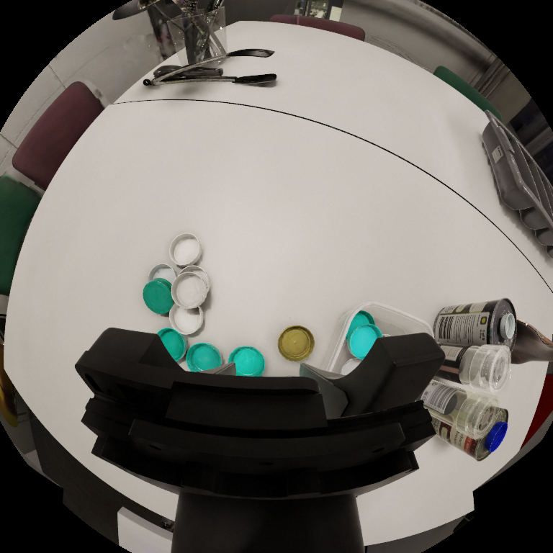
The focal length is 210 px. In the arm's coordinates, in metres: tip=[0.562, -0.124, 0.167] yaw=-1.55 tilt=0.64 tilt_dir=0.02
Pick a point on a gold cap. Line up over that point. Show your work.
Gold cap: at (293, 338)
Where the gripper would land: (267, 350)
Error right in the picture ≈ 0.028 m
Error up in the picture ≈ 0.013 m
Picture right, in the arm's axes = (cos(yaw), sin(yaw)) = (cos(-1.55), sin(-1.55)) = (0.021, -1.000)
Picture up, in the arm's axes = (-sin(yaw), cos(yaw)) = (1.000, 0.021)
Move = error right · picture right + error up · picture up = 0.028 · (0.021, -1.000) + 0.013 · (1.000, 0.021) = (0.014, -0.028) m
Target = tip + move = (0.562, -0.124) + (0.014, -0.028) = (0.576, -0.152) m
Length of the move = √(0.014² + (-0.028)²) = 0.031 m
Lined up before the move (within 0.02 m)? 0.031 ≥ 0.02, so no
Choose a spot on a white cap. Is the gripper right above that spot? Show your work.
White cap: at (178, 250)
Where the gripper would land: (267, 350)
Error right in the picture ≈ -0.114 m
Error up in the picture ≈ 0.114 m
Picture right, in the arm's axes = (cos(yaw), sin(yaw)) = (cos(-1.55), sin(-1.55)) = (0.021, -1.000)
Picture up, in the arm's axes = (-sin(yaw), cos(yaw)) = (1.000, 0.021)
Move = error right · picture right + error up · picture up = -0.114 · (0.021, -1.000) + 0.114 · (1.000, 0.021) = (0.112, 0.116) m
Target = tip + move = (0.562, -0.124) + (0.112, 0.116) = (0.674, -0.008) m
Length of the move = √(0.112² + 0.116²) = 0.161 m
Lined up (within 0.02 m)? 0.161 ≥ 0.02, so no
